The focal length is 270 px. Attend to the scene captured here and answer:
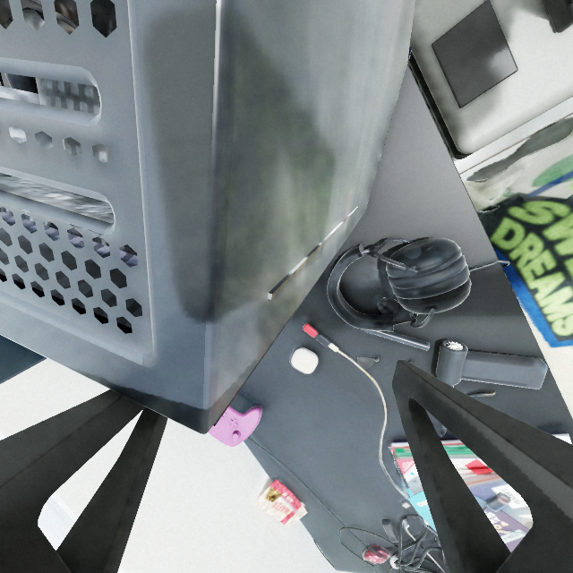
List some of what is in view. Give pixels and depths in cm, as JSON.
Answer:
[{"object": "black handheld air blower", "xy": [525, 370], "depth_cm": 43.3}, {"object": "black headphones", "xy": [423, 272], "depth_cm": 37.3}]

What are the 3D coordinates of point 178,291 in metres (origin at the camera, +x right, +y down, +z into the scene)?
(-0.021, 0.001, 0.054)

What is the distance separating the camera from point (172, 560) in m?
0.564

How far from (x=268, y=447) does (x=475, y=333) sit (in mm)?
616

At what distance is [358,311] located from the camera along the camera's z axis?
1.725 feet

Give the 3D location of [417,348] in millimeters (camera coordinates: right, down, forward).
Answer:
(246, 117, 513)

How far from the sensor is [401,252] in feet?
1.319

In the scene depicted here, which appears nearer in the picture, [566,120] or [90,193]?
[90,193]

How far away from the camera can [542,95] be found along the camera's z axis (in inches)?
29.84

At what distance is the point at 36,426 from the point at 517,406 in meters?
0.660

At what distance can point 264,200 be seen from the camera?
0.061m

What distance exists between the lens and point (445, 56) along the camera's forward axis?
791mm

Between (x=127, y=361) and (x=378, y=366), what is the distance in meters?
0.557

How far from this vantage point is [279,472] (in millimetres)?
802

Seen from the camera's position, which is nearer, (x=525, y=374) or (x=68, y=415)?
(x=68, y=415)

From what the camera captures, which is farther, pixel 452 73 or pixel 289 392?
pixel 452 73

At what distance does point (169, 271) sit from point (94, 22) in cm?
31.5

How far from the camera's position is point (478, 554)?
7.5 centimetres
